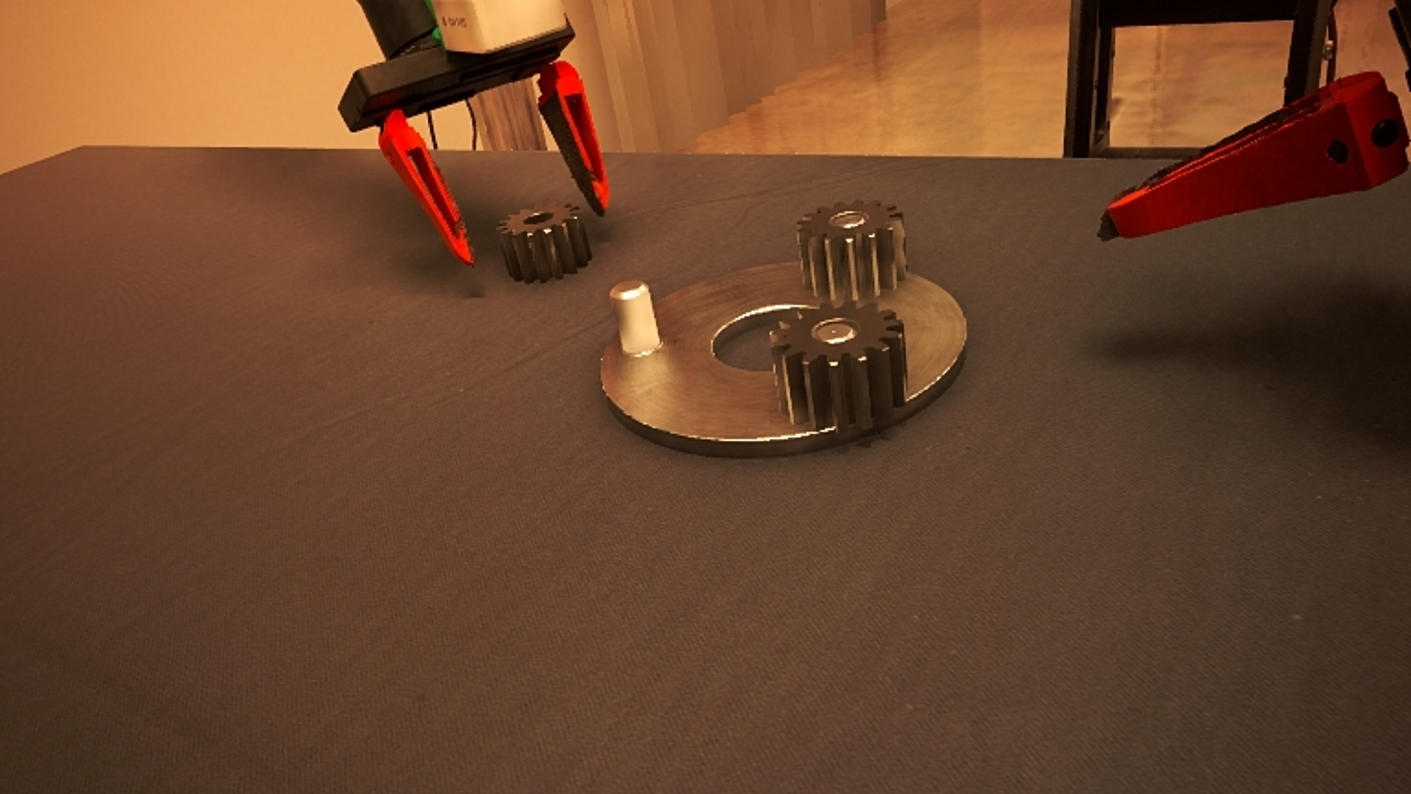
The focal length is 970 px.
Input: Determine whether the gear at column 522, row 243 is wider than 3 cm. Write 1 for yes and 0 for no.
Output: 1
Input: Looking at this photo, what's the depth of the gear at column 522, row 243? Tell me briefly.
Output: Around 46.3 cm.
